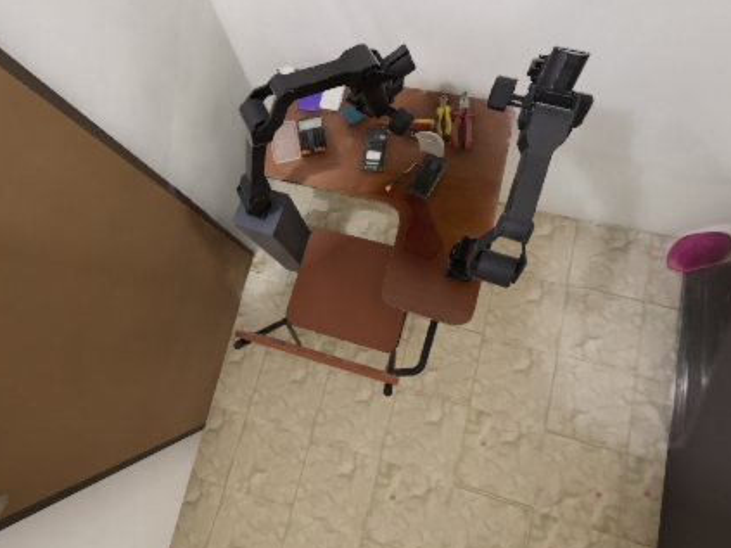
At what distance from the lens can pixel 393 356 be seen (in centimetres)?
113.2

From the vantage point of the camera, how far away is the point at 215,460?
5.154 feet

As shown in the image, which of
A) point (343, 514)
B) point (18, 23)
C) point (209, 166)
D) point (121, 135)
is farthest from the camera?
point (343, 514)

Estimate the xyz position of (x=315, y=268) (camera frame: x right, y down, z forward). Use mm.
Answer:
(-189, -21, 1294)

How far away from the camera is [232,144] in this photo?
130.6 centimetres

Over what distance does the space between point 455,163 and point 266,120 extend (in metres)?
0.599

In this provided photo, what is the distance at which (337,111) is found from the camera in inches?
44.28

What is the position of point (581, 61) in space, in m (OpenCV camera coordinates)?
(0.341, -0.340, 0.588)

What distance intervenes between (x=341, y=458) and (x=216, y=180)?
125.8 cm

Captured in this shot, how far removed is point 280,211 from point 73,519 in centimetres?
100.1

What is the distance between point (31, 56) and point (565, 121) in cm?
90.0

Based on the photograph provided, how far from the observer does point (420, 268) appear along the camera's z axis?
3.348ft

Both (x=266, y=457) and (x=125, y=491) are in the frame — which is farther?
(x=266, y=457)

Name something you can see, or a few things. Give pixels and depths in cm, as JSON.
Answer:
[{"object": "phone back cover", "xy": [422, 182], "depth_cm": 107.0}, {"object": "red pliers", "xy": [469, 130], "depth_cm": 107.6}]

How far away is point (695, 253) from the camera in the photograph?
61.26 inches

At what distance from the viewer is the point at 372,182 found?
107.6 centimetres

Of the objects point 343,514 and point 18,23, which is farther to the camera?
point 343,514

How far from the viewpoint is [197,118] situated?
106.1cm
